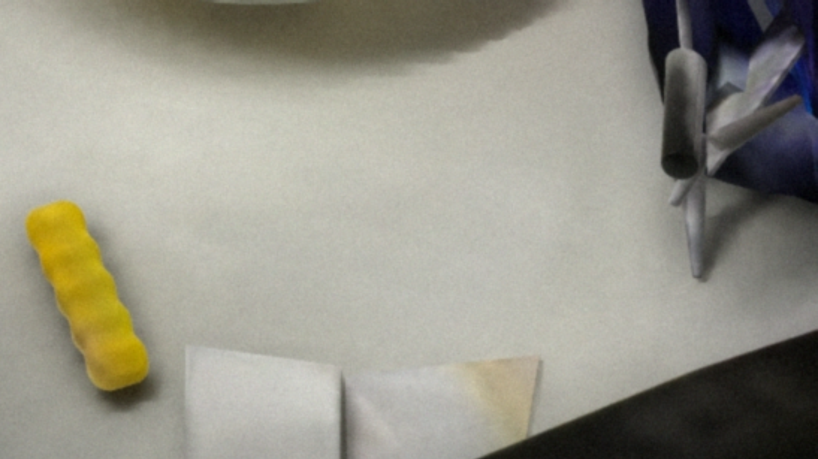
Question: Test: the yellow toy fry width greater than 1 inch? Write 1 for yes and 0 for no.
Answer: 0

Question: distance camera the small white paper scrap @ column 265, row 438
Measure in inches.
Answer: 29.9 inches

